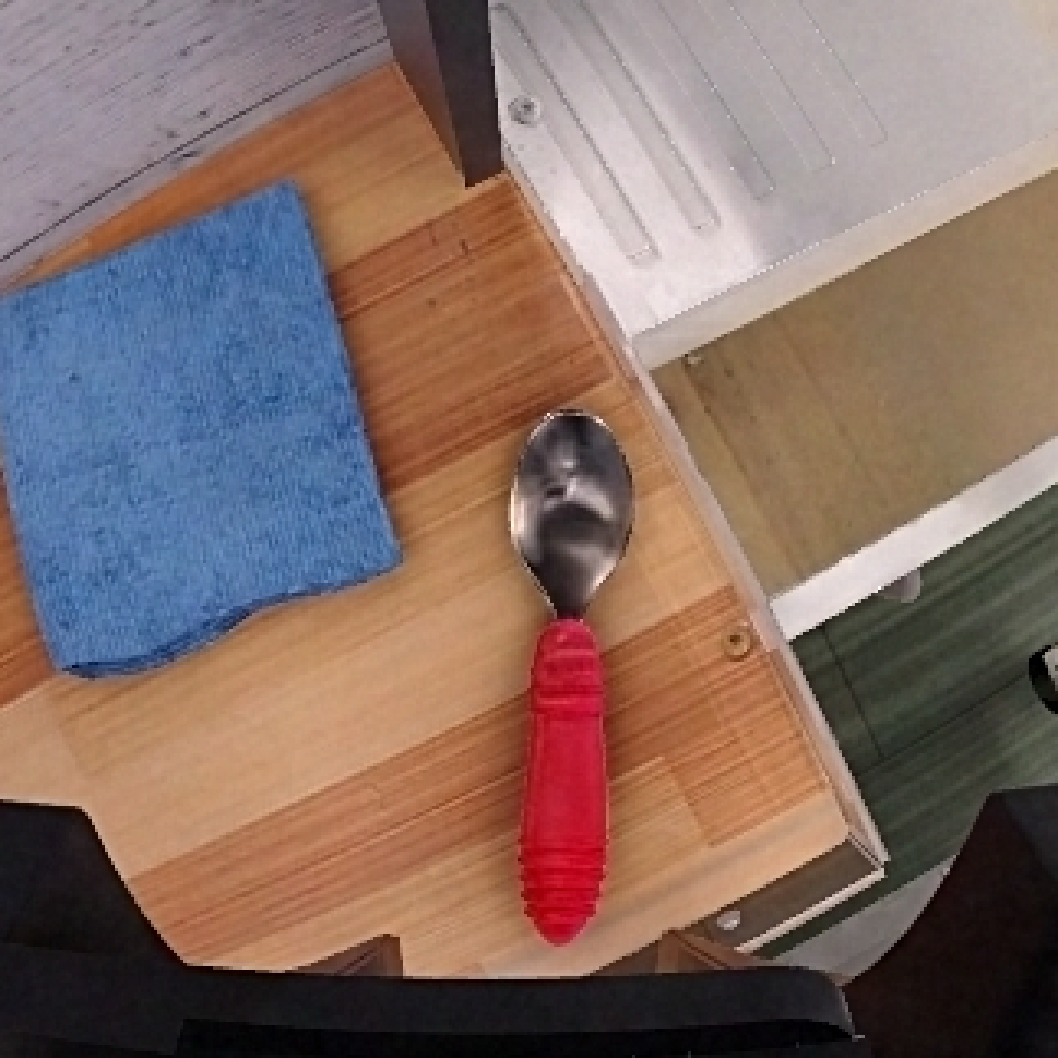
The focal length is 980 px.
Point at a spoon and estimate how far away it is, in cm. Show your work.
Pixel: (574, 496)
Endpoints: (571, 409), (571, 939)
Span in pixels = 939 − 409 = 530 px
True span ≈ 13.3 cm
Depth = focal length × true span / span in pixels = 980 × 13.3 / 530 = 24.6 cm
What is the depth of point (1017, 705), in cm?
74.7
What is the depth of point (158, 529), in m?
0.245
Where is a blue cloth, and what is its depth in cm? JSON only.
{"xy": [175, 352], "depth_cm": 24.5}
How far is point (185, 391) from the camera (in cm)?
24.5
